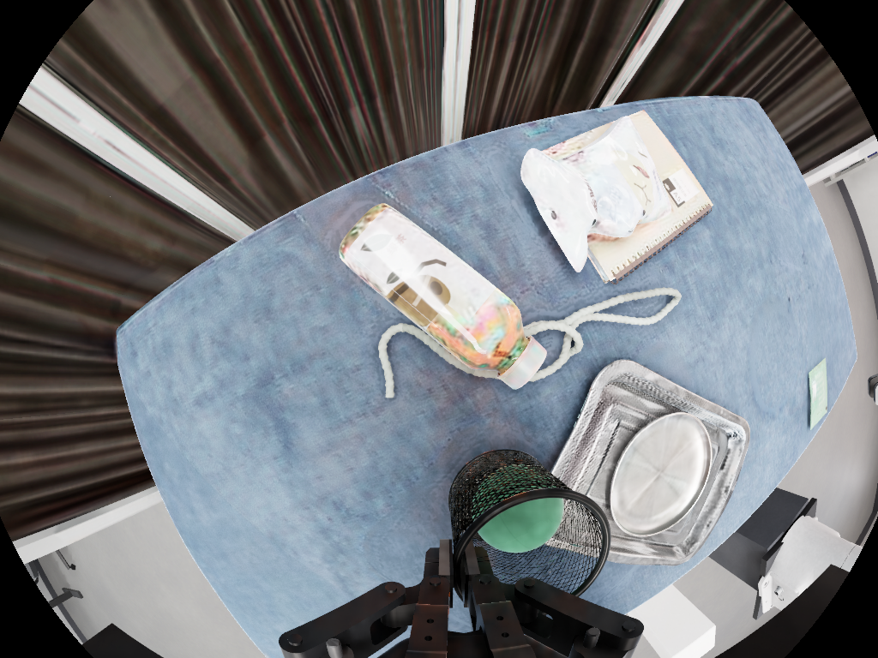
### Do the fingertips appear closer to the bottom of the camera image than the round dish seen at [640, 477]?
Yes

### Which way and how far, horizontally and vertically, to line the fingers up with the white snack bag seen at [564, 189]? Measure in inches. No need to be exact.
Right 4 inches, up 10 inches

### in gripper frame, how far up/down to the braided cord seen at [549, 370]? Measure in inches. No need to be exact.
Up 4 inches

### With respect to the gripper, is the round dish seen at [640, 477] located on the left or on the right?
Right

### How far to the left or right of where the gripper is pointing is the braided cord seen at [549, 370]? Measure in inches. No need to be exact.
Right 3 inches

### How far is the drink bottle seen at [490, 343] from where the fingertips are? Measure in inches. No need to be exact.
5 inches

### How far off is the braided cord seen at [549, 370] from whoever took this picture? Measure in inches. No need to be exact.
11 inches

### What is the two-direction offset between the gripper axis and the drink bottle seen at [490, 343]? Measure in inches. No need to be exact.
Right 1 inch, up 5 inches

